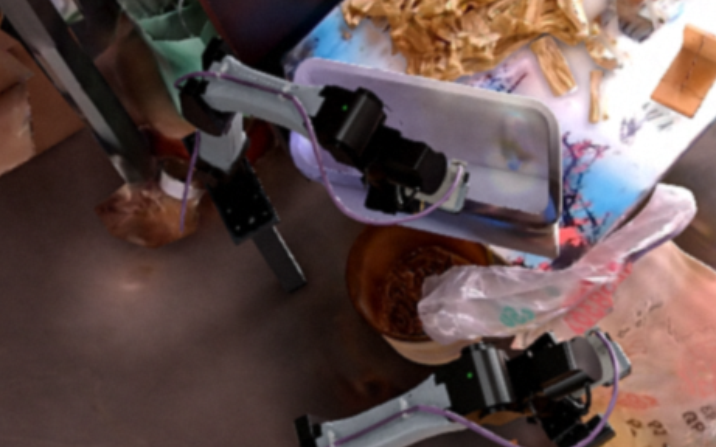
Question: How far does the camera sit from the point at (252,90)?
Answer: 6.6 feet

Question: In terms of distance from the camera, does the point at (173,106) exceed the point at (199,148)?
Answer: yes

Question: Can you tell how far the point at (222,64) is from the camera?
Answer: 6.7 feet

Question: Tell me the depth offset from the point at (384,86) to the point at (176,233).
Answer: 2.3 feet

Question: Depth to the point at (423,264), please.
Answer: 9.3 feet

